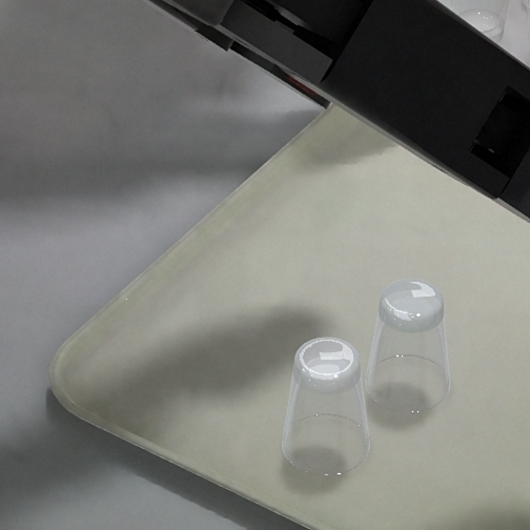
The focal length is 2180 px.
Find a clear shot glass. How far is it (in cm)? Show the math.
Pixel: (395, 379)
Edges: (407, 278), (407, 413)
Apparent size = 413 − 278 = 135 px
Actual size ≈ 5.2 cm
Depth = focal length × actual size / apparent size = 2180 × 5.2 / 135 = 84.0 cm
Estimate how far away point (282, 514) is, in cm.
78.1
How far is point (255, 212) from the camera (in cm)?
92.9
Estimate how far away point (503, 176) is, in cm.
68.4
